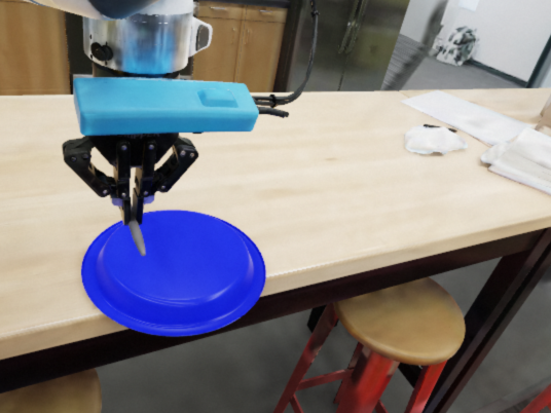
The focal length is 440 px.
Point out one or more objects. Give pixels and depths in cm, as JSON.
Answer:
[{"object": "crumpled napkin", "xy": [428, 139], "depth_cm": 96.9}, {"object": "blue plate", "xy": [183, 284], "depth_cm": 49.5}, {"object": "stool", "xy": [424, 324], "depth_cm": 99.1}]

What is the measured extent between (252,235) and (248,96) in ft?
0.974

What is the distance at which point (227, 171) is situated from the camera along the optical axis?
2.497 ft

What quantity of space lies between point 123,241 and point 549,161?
2.823ft

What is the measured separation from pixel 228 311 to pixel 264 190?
27.3 centimetres

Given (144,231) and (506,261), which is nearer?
(144,231)

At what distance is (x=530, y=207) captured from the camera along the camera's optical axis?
855 mm

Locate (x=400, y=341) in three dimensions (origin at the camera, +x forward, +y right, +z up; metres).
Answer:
(0.938, 0.262, -0.284)

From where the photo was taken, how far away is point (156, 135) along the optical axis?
428 mm

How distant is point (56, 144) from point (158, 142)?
392 millimetres

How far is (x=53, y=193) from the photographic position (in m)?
0.624

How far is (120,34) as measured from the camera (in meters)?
0.334

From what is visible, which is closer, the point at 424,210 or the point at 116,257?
the point at 116,257

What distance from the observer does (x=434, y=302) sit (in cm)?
105.5

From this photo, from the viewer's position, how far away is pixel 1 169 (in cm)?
64.9

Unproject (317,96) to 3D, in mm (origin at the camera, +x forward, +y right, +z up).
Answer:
(1146, 107, 285)

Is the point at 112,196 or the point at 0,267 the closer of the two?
the point at 112,196

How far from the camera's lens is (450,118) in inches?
46.28
